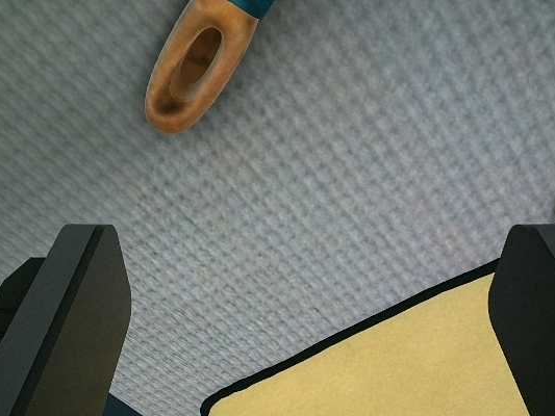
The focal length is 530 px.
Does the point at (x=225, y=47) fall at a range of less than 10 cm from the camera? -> nope
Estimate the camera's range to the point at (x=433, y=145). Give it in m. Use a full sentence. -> The estimated depth of the point at (x=433, y=145) from the camera is 0.26 m.
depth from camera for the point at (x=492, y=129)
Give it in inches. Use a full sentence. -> Relative to the camera, the point at (x=492, y=129) sits at a depth of 10 in.
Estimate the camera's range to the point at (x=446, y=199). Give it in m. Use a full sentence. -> From the viewpoint of this photo, the point at (x=446, y=199) is 0.28 m away.
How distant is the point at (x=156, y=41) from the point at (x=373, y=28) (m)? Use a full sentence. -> The direct distance between the point at (x=373, y=28) and the point at (x=156, y=41) works out to 0.09 m.
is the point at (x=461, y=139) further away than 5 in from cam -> yep
